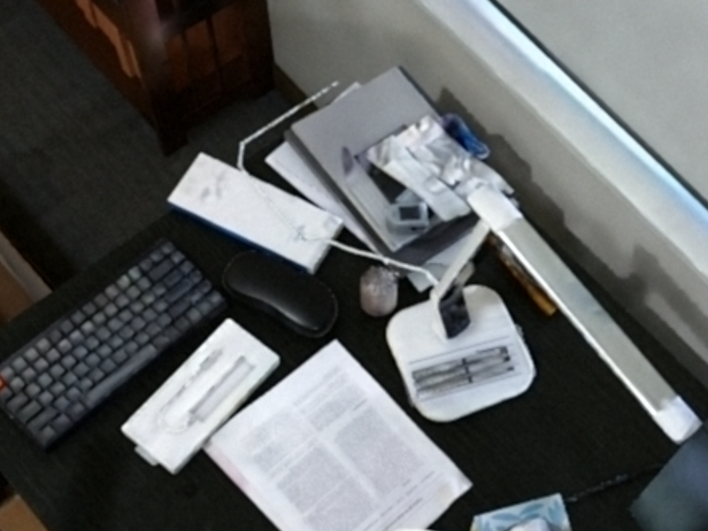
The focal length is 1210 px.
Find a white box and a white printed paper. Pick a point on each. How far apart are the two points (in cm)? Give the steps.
White box: at (202, 402), depth: about 164.4 cm
White printed paper: at (302, 460), depth: about 162.3 cm
Gap across the image: about 15.8 cm
Depth gap = 164.4 - 162.3 = 2.1 cm
Distance = sqrt(gap across the image^2 + depth gap^2) = sqrt(15.8^2 + 2.1^2) = 15.9 cm
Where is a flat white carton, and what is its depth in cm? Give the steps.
Pixel: (229, 188)
Edge pixels: (183, 178), (329, 248)
Apparent span = sqrt((329 - 183)^2 + (248 - 178)^2) = 162 px
Physical span: about 24.2 cm
Distance = focal length * physical span / apparent span = 1210 * 24.2 / 162 = 180.8 cm
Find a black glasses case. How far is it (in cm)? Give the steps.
Pixel: (250, 288)
Edge pixels: (229, 263), (335, 320)
Apparent span = sqrt((335 - 229)^2 + (320 - 263)^2) = 120 px
Physical span: about 17.0 cm
Distance = focal length * physical span / apparent span = 1210 * 17.0 / 120 = 171.4 cm
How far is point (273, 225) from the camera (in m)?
1.751
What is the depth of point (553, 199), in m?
2.015
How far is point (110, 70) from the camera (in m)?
2.624
